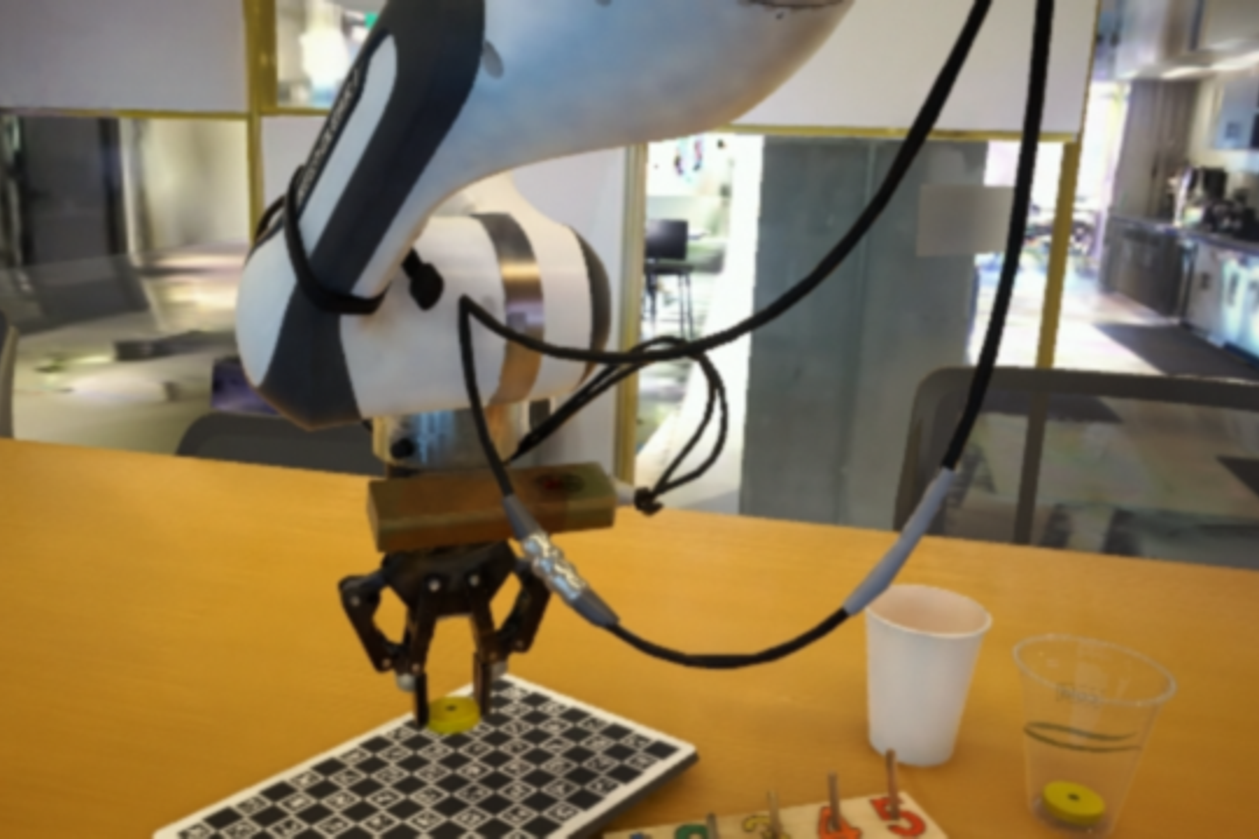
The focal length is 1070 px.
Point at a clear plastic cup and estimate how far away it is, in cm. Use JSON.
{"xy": [1082, 767], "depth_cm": 67.0}
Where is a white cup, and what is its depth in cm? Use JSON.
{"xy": [922, 686], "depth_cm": 74.7}
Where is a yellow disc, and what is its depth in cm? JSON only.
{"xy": [441, 711], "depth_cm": 69.8}
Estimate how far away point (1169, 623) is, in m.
1.022
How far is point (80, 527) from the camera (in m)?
1.191
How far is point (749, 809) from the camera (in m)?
0.712
